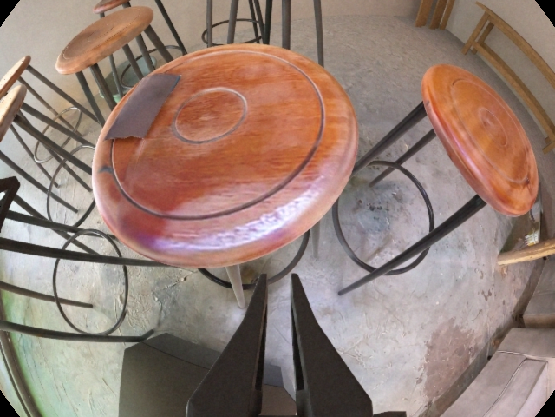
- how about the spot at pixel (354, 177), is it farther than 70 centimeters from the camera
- yes
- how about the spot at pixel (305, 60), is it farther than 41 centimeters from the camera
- no
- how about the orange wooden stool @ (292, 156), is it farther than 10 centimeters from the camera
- yes
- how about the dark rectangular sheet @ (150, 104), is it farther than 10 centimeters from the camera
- yes
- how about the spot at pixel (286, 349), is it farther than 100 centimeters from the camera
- no
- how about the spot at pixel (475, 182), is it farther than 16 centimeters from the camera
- yes
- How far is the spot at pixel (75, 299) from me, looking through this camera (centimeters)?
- about 79.9 centimeters
